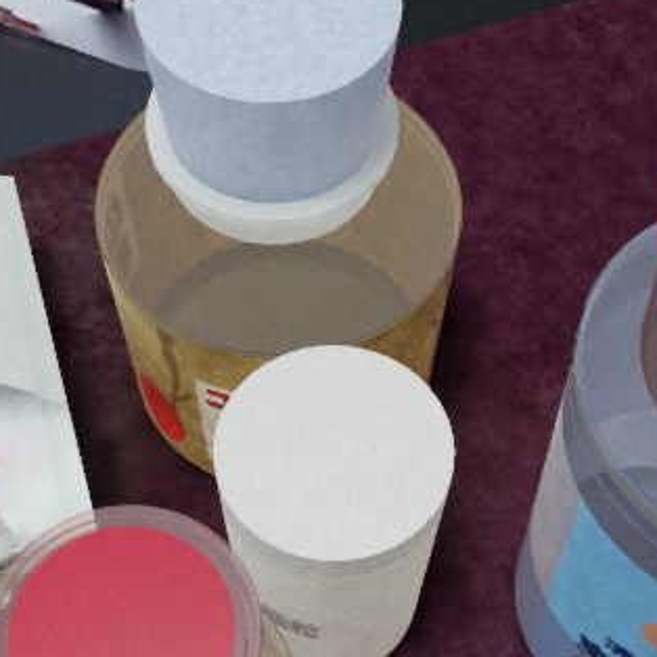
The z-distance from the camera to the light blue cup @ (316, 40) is 14.8 inches.
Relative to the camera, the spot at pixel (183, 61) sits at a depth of 14.6 inches.
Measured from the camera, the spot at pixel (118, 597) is 13.0 inches away.
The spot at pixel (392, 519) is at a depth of 14.4 inches.
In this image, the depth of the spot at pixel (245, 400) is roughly 15.1 inches.
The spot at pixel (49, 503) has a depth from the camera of 16.3 inches.
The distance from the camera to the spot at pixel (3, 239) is 18.9 inches.
